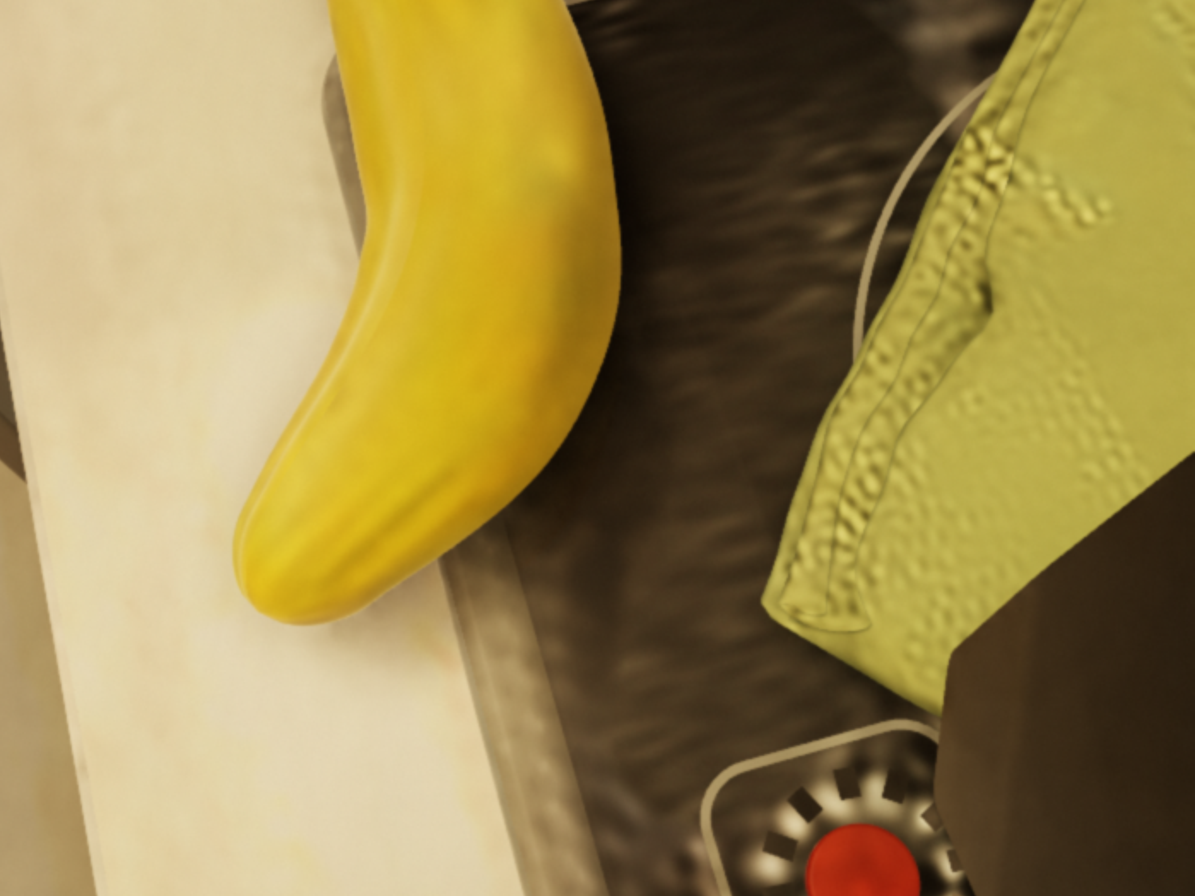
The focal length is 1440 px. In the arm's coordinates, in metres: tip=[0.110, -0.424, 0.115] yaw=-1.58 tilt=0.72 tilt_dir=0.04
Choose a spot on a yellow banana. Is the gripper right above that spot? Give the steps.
Yellow banana: at (474, 400)
Going straight down, the gripper lands at: (492, 823)
Error right in the image ≈ 0.000 m
Error up in the image ≈ 0.039 m
Image right, in the arm's axes = (cos(yaw), sin(yaw)) = (cos(-1.58), sin(-1.58)) = (-0.009, -1.000)
Image up, in the arm's axes = (-sin(yaw), cos(yaw)) = (1.000, -0.009)
Move = error right × image right + error up × image up = 0.000 × (-0.009, -1.000) + 0.039 × (1.000, -0.009) = (0.039, 0.000) m
Goal = tip + move = (0.110, -0.424) + (0.039, 0.000) = (0.149, -0.424) m
Distance to move = √(0.039² + 0.000²) = 0.039 m
Lined up (within 0.02 m)? 0.039 ≥ 0.02, so no
